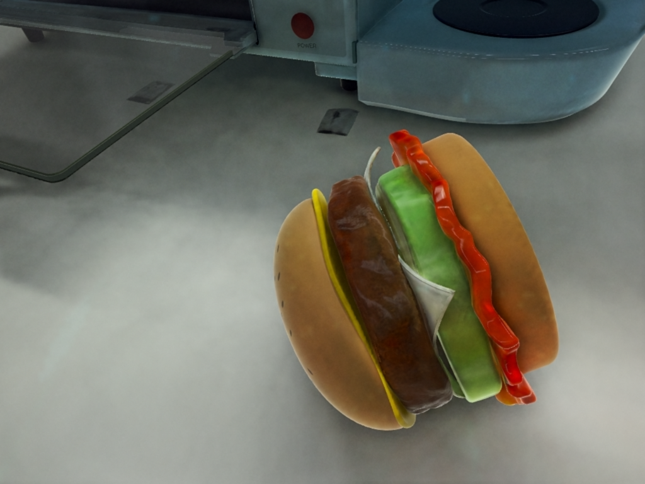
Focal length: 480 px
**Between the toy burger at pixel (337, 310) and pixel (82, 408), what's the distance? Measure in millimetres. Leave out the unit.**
107

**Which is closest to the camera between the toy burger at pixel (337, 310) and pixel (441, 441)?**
toy burger at pixel (337, 310)

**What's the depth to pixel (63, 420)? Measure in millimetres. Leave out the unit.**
158

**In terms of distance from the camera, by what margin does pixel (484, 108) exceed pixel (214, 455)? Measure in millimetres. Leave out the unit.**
92

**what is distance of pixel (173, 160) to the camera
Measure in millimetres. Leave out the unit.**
259

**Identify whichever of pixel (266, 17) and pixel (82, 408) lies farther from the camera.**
pixel (266, 17)

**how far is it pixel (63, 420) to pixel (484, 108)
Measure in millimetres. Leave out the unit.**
222

